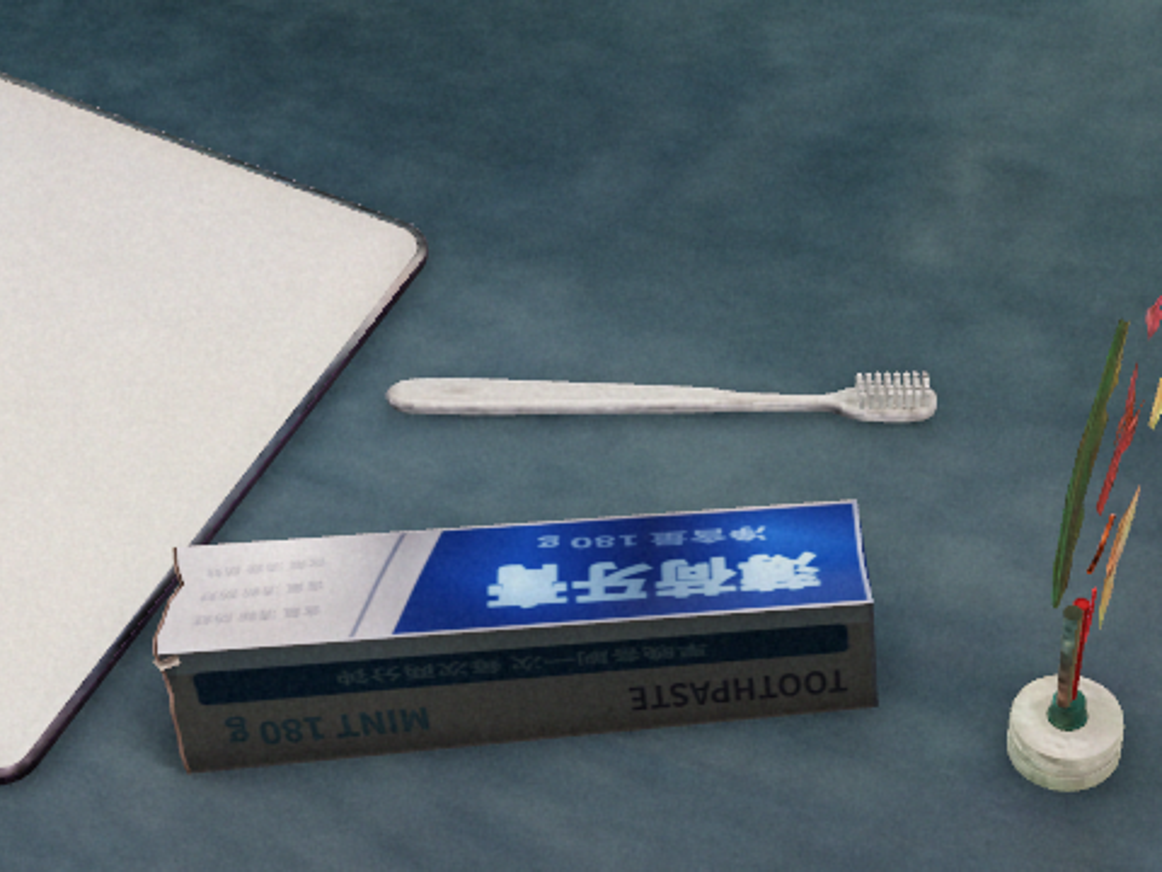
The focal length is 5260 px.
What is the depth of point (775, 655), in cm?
175.0
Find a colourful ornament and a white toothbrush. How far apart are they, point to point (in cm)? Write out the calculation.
Colourful ornament: at (1088, 735), depth ≈ 173.6 cm
White toothbrush: at (487, 393), depth ≈ 186.0 cm
Difference across the image ≈ 22.6 cm
Depth difference = 186.0 − 173.6 = 12.4 cm
Straight-line distance = √(difference across the image² + depth difference²) = √(22.6² + 12.4²) = 25.8 cm
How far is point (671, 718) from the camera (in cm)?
175.9
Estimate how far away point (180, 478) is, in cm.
183.6
